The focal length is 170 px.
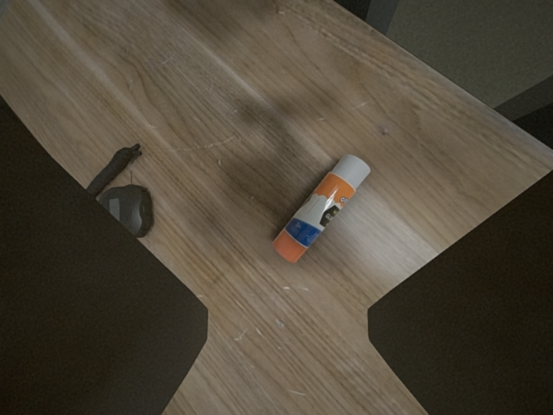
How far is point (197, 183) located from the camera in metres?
0.186

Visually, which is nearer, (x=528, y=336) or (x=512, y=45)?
(x=528, y=336)

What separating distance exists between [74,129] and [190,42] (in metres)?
0.194

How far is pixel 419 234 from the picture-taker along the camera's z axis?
0.464ft

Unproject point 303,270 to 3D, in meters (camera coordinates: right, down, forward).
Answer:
(0.026, 0.060, 0.161)

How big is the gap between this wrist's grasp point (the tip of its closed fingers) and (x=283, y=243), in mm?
74

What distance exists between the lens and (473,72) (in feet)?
2.810

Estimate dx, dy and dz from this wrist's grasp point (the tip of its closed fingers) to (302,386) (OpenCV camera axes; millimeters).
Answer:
(20, 122, 92)

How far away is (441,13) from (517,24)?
33.4 cm

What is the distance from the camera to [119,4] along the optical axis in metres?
0.215

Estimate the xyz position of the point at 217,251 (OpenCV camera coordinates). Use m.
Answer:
(-0.062, 0.047, 0.180)

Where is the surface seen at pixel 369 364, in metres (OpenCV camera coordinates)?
(0.081, 0.136, 0.147)

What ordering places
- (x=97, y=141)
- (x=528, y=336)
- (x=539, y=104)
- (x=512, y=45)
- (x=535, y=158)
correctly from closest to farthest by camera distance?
(x=528, y=336), (x=535, y=158), (x=97, y=141), (x=539, y=104), (x=512, y=45)

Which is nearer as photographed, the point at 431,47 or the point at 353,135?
the point at 353,135

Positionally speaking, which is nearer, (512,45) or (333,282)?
(333,282)

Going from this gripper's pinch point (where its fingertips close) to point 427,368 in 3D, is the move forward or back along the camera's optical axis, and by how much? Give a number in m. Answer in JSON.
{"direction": "back", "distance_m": 0.026}

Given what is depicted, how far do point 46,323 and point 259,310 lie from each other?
172 mm

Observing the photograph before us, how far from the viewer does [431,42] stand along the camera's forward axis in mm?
897

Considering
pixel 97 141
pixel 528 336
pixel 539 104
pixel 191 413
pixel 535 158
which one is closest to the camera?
pixel 528 336

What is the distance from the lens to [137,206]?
18.1 cm

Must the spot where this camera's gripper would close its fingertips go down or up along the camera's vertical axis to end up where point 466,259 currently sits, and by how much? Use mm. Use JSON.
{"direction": "up", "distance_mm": 35}

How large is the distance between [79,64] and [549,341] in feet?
1.378

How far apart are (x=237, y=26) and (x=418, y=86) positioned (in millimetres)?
189

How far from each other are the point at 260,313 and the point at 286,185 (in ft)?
0.423

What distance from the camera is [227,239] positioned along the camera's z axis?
0.178 meters

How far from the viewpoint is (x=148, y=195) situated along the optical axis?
0.194 meters

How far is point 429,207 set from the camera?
140 mm
